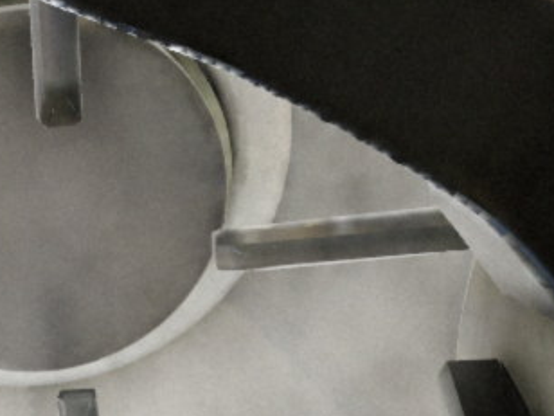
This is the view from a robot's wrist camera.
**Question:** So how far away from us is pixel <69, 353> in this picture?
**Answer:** 0.272 m

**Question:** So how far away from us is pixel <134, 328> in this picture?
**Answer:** 0.273 m

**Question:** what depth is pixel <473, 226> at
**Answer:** 0.152 m

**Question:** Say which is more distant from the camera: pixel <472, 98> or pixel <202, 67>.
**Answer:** pixel <202, 67>

